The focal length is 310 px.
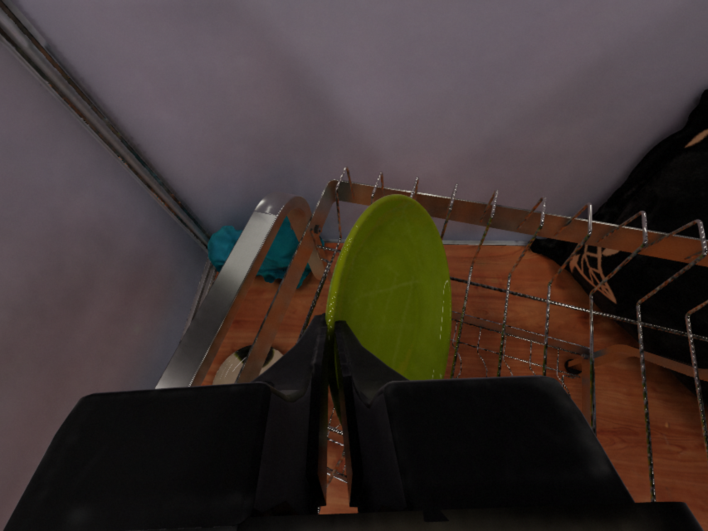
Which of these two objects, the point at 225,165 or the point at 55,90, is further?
the point at 225,165

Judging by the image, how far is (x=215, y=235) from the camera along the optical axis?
0.635 meters

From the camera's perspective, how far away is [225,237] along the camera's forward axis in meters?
0.633

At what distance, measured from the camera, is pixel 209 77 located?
40.2cm

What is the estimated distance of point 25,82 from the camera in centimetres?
37.2

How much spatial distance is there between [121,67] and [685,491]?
950 millimetres

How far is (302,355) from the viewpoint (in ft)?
0.304

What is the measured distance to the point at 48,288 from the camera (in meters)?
0.404

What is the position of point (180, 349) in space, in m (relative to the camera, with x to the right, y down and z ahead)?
(-0.098, 0.047, 0.167)

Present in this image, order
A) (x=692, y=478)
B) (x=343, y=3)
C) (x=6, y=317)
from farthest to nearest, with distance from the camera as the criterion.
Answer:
(x=692, y=478) → (x=6, y=317) → (x=343, y=3)

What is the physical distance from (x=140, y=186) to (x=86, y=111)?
162mm

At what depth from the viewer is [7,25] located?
12.77 inches

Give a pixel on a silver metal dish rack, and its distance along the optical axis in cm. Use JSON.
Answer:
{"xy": [262, 222], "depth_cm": 20.5}

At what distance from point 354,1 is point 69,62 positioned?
388mm

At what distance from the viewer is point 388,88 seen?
0.405 metres

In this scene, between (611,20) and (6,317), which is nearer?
(611,20)

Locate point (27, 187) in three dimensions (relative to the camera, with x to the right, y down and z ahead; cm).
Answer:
(-42.6, -10.1, 37.7)

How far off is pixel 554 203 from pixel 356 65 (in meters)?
0.425
